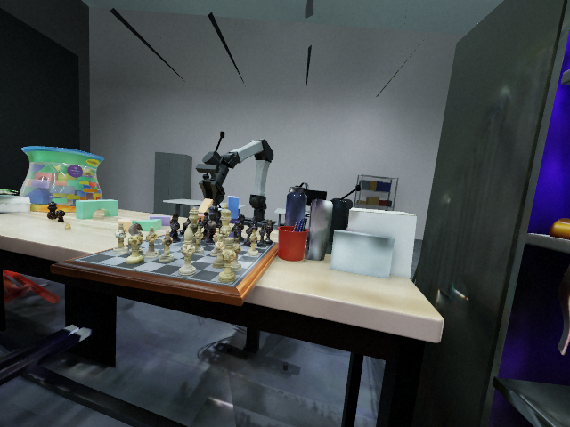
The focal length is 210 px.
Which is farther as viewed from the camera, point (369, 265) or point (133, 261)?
point (369, 265)

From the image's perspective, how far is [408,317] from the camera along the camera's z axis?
36.7 cm

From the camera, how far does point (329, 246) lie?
0.686 metres

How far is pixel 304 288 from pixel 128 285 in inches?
12.50

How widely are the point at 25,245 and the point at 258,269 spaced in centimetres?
65.7

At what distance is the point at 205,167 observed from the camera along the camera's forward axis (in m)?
0.870

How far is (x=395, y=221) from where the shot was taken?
1.751 ft

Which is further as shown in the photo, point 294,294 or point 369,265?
point 369,265

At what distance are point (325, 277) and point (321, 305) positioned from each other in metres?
0.097

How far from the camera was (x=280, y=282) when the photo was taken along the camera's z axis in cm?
44.8

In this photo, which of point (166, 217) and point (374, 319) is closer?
point (374, 319)

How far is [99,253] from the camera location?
463 millimetres

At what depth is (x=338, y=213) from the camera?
69.4 centimetres

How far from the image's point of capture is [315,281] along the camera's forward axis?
46.8 cm

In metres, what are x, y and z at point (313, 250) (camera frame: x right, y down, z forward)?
(0.080, 0.105, 0.611)

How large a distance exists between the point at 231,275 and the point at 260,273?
8.0cm

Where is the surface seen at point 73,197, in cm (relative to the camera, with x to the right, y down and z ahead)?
(-100.6, -7.4, 102.2)
